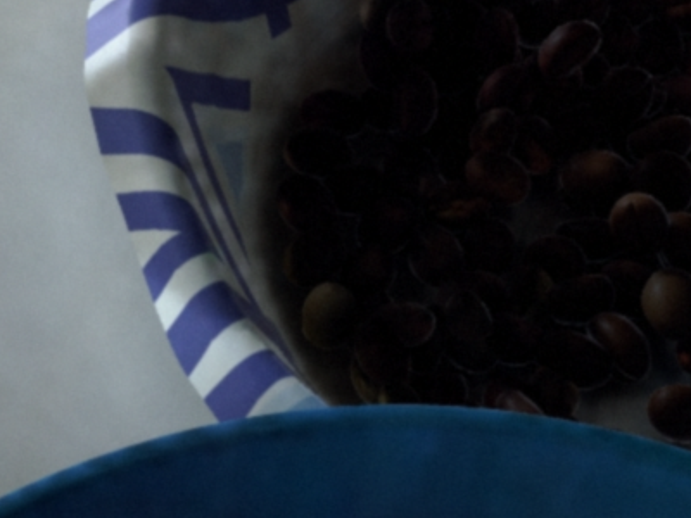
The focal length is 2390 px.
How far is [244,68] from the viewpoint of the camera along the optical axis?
0.330 m

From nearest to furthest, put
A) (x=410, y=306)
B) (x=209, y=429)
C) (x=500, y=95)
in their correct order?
(x=209, y=429) < (x=410, y=306) < (x=500, y=95)

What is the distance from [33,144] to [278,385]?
7.4 centimetres

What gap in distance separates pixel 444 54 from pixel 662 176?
0.121 feet

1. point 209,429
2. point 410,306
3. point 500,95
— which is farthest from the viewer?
point 500,95

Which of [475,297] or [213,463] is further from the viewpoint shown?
[475,297]

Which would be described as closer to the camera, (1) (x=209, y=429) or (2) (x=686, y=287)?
(1) (x=209, y=429)

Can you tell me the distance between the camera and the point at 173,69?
305mm

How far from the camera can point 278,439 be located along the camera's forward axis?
0.789ft

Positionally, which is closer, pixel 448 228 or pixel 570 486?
pixel 570 486

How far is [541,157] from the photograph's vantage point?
33.8cm

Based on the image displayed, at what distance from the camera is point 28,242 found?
328 mm

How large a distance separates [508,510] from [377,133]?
10.5 cm

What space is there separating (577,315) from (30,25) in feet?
0.298

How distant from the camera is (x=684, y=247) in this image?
12.90 inches

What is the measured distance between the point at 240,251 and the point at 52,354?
2.9 cm

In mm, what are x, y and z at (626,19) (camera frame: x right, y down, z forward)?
(42, -36, 356)

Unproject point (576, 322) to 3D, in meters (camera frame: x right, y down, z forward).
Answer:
(0.032, 0.009, 0.327)

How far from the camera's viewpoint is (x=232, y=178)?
0.323 metres

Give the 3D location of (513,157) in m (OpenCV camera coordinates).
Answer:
(0.024, -0.014, 0.335)

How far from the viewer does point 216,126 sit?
319 mm

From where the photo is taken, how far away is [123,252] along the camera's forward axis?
0.330m

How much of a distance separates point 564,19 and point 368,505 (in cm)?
12.1
